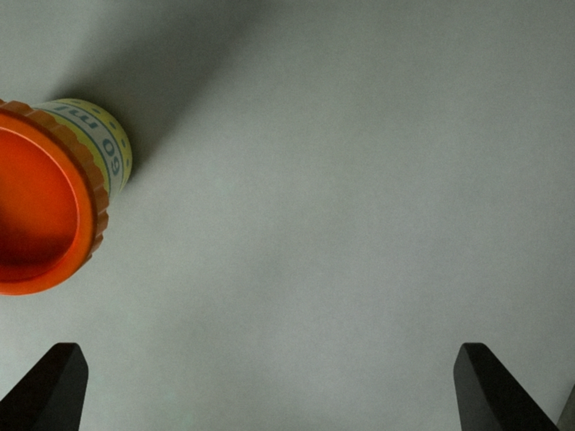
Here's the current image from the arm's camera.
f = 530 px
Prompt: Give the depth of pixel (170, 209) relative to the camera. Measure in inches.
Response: 7.4

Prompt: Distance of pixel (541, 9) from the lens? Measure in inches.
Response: 6.5

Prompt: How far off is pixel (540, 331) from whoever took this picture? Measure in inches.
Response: 8.1

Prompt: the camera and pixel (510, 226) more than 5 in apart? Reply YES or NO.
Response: YES.

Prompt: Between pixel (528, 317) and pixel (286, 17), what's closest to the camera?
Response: pixel (286, 17)

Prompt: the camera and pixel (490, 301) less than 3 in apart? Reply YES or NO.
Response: NO.

